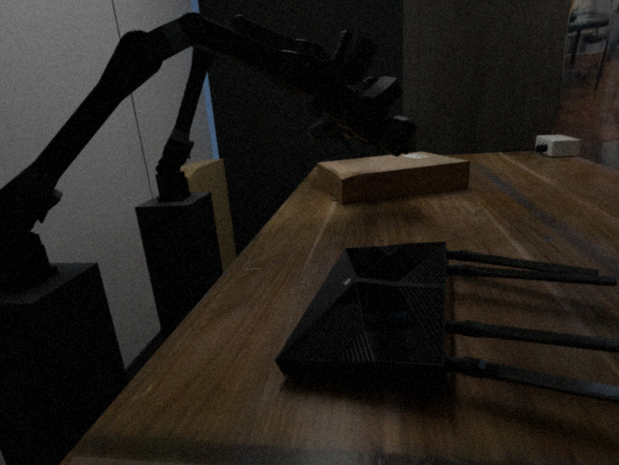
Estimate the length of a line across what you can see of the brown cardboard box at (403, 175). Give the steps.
Physical size: about 33.4 cm
Opposite edges: (317, 185), (469, 169)
Size in pixels = sqrt((469 - 317)^2 + (185 - 169)^2) = 153 px
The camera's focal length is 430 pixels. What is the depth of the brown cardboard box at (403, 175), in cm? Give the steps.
Distance from the camera = focal length * physical size / size in pixels = 430 * 33.4 / 153 = 93.9 cm
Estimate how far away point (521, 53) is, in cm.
223.5
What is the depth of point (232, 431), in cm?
30.5
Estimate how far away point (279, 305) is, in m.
0.482
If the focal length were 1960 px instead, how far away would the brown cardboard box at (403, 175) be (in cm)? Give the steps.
Distance from the camera = focal length * physical size / size in pixels = 1960 * 33.4 / 153 = 427.9 cm
